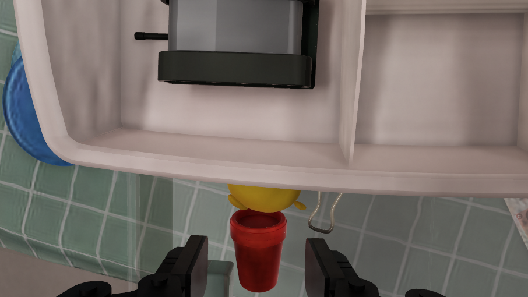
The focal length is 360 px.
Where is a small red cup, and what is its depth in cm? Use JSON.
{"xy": [249, 231], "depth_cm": 15.7}
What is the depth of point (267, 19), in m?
0.10
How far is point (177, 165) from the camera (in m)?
0.10
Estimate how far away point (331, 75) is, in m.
0.12
